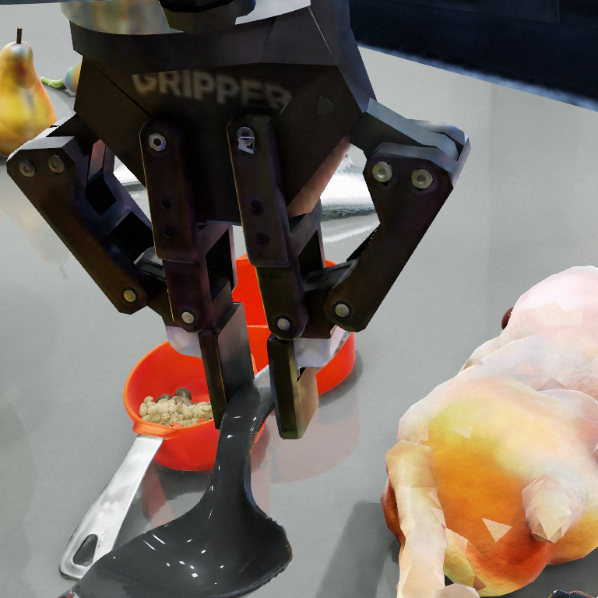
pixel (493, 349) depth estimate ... 51cm
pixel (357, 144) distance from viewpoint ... 27cm
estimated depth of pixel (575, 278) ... 48cm
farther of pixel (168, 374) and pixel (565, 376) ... pixel (168, 374)
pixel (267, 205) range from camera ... 28cm
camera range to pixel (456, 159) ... 28cm
